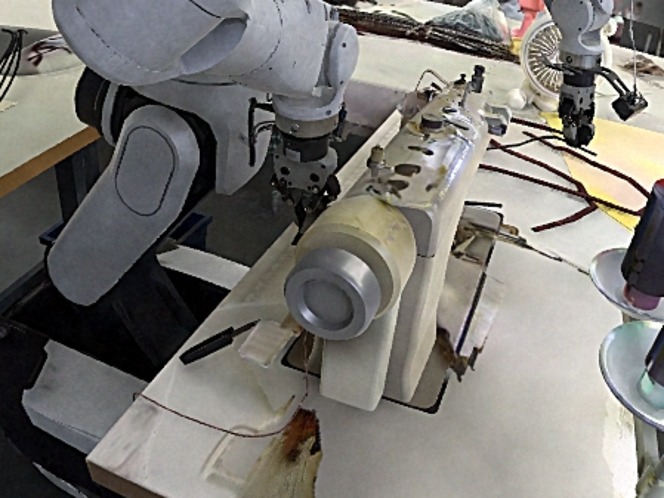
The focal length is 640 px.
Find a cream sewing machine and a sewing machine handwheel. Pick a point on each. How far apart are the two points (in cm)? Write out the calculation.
Cream sewing machine: at (383, 212), depth ~ 56.6 cm
Sewing machine handwheel: at (343, 281), depth ~ 50.6 cm
Offset across the image ~ 6.9 cm
Depth offset = 56.6 - 50.6 = 6.0 cm
Total distance = sqrt(offset across the image**2 + depth offset**2) = sqrt(6.9**2 + 6.0**2) = 9.1 cm
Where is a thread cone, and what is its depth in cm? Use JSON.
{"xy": [646, 251], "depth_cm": 53.6}
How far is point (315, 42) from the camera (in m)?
0.580
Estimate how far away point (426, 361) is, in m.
0.732
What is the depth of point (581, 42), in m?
1.018
